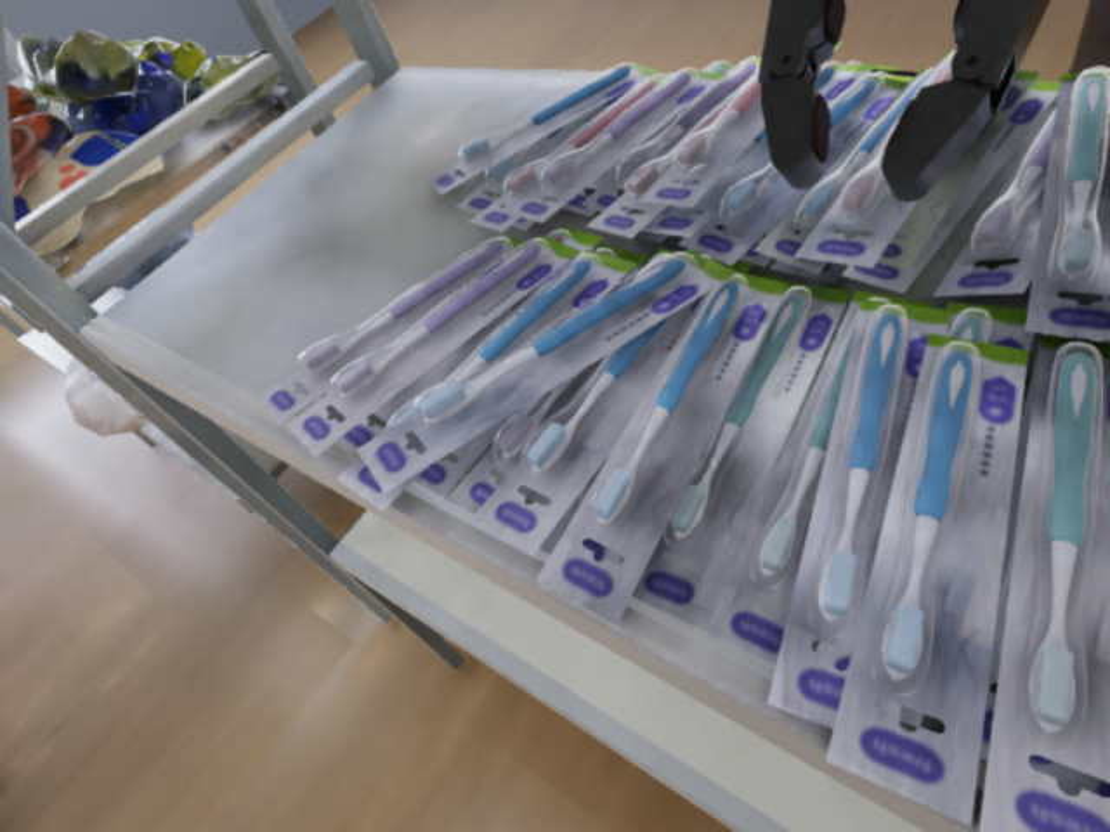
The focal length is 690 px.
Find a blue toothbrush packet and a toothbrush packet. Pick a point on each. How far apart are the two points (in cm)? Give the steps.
Blue toothbrush packet: at (613, 80), depth ≈ 63.9 cm
Toothbrush packet: at (680, 422), depth ≈ 36.9 cm
Gap across the image ≈ 31.6 cm
Depth gap = 63.9 - 36.9 = 27.0 cm
Distance = √(gap across the image² + depth gap²) = √(31.6² + 27.0²) = 41.6 cm
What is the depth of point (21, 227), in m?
0.799
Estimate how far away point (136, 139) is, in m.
0.909
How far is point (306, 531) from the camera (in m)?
0.981
